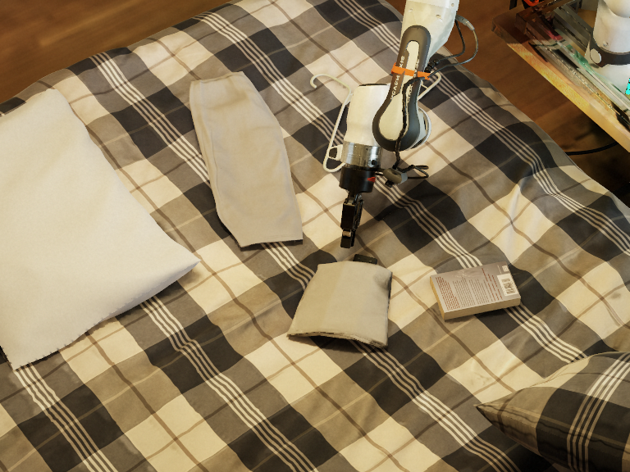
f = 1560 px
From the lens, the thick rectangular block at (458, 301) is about 3.3 m away.
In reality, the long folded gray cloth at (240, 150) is 0.2 m wide.
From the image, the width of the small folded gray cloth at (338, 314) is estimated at 0.2 m.
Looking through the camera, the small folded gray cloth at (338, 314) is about 3.3 m away.
